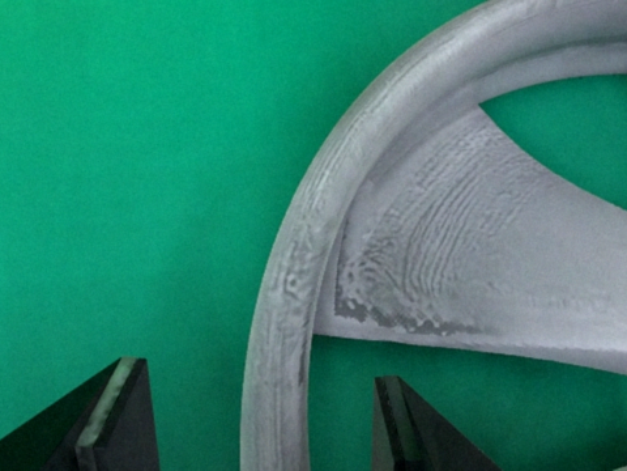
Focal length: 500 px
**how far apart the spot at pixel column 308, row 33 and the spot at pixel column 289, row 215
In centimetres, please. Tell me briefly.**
approx 12.2 cm

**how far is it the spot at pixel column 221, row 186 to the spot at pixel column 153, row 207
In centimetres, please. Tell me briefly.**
Estimated: 2.5 cm.

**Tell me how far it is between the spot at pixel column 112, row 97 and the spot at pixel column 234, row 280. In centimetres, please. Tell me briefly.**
9.4 cm or so.

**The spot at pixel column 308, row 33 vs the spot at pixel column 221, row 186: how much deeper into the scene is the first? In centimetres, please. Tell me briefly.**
Just about 3.5 cm.

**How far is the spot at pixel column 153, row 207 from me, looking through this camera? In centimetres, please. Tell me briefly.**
Roughly 17.7 cm.

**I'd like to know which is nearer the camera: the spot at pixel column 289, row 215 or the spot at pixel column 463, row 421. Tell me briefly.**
The spot at pixel column 289, row 215 is closer.

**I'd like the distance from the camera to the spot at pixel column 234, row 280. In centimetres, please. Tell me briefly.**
Roughly 16.6 cm.

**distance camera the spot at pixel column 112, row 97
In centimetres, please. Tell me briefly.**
Roughly 19.9 cm.

